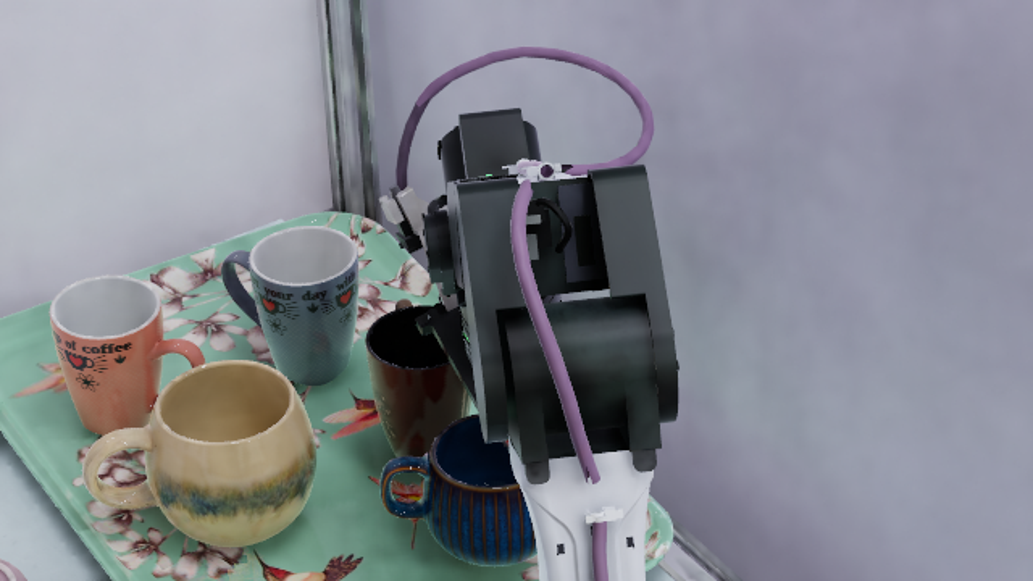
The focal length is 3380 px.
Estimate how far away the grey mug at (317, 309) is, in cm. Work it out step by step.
Actual span: about 9.7 cm
Edge pixels: (269, 234), (350, 360)
Span in pixels = sqrt((350 - 269)^2 + (360 - 234)^2) = 150 px
Distance from the camera = focal length * actual span / span in pixels = 3380 * 9.7 / 150 = 218.6 cm
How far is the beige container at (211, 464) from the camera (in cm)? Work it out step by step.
Actual span: about 10.9 cm
Edge pixels: (157, 397), (270, 537)
Span in pixels = sqrt((270 - 157)^2 + (537 - 397)^2) = 180 px
Distance from the camera = focal length * actual span / span in pixels = 3380 * 10.9 / 180 = 204.7 cm
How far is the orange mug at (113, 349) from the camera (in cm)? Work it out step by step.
Actual span: about 7.7 cm
Edge pixels: (67, 385), (162, 313)
Span in pixels = sqrt((162 - 67)^2 + (385 - 313)^2) = 119 px
Distance from the camera = focal length * actual span / span in pixels = 3380 * 7.7 / 119 = 218.7 cm
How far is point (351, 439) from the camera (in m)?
2.150
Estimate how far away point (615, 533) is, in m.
1.590
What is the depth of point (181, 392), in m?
2.072
